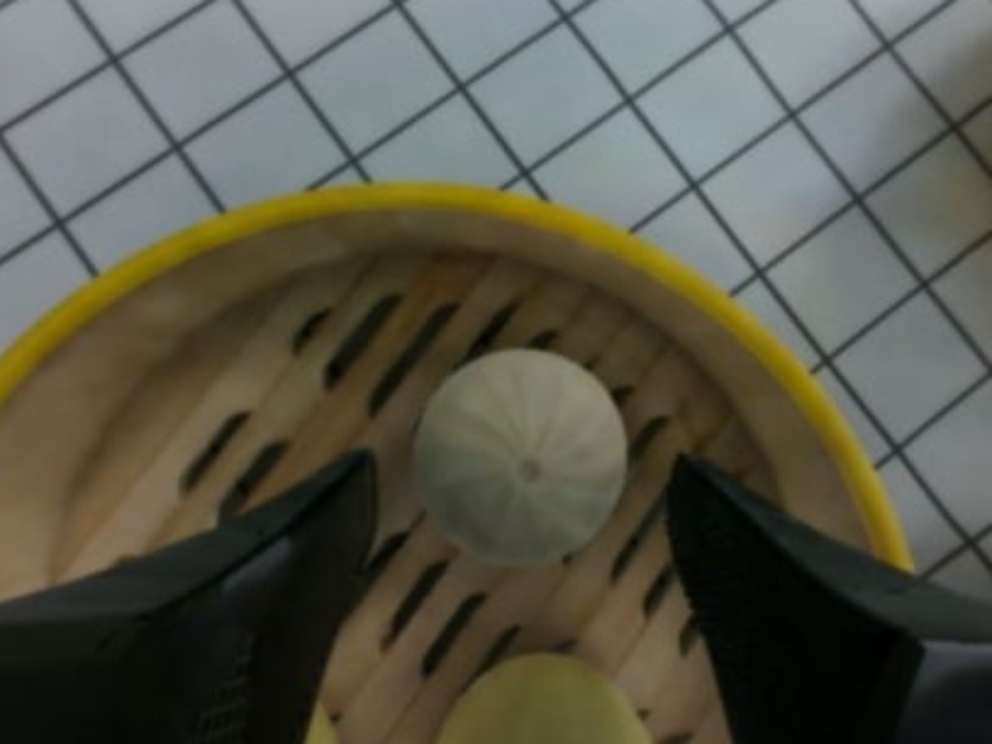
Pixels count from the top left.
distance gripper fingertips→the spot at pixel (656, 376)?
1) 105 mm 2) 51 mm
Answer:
2) 51 mm
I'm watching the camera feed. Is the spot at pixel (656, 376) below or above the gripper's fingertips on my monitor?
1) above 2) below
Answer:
1) above
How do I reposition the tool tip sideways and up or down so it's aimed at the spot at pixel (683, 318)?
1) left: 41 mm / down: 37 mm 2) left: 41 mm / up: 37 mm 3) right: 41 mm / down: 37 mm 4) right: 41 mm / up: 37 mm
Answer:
4) right: 41 mm / up: 37 mm
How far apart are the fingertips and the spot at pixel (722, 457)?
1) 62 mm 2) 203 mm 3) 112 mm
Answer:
1) 62 mm
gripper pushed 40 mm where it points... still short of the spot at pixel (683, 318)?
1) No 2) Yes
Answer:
1) No
